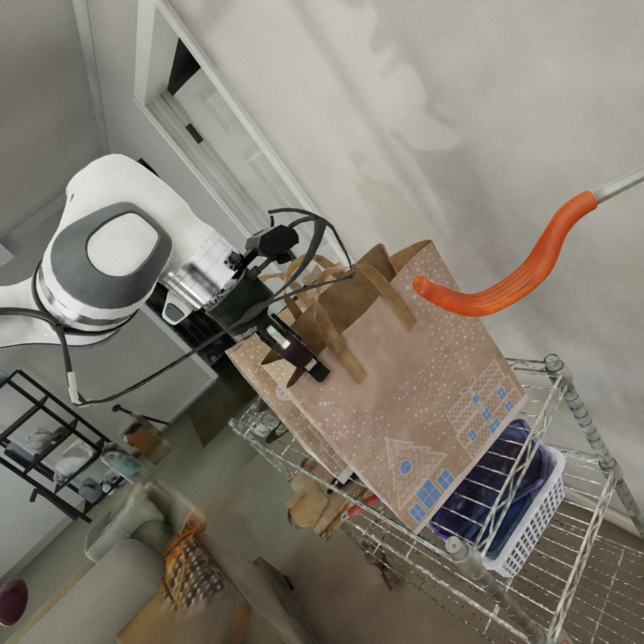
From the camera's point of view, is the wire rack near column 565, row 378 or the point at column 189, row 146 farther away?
point at column 189, row 146

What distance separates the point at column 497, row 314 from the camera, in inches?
40.7

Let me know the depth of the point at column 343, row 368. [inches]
22.4

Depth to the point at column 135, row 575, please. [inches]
60.6

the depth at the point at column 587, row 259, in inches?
28.1

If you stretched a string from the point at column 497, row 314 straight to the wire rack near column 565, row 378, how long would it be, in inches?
12.0

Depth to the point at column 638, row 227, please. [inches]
23.9

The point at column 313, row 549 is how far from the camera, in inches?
83.2

